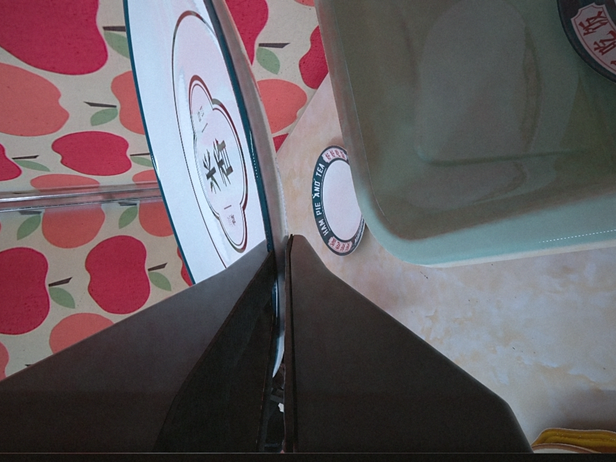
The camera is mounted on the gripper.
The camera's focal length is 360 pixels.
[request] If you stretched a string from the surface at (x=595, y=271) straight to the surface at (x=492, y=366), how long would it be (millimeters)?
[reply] 147 millimeters
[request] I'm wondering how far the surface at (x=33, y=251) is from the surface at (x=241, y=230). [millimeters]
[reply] 870 millimeters
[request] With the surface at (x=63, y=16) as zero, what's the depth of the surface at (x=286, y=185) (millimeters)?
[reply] 413 millimeters
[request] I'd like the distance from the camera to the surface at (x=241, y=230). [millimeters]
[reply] 150 millimeters
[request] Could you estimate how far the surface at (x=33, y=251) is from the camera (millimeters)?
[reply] 799 millimeters
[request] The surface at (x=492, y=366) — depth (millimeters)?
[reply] 367 millimeters
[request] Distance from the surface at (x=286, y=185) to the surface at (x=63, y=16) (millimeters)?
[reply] 501 millimeters
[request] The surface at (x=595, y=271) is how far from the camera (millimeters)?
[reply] 269 millimeters
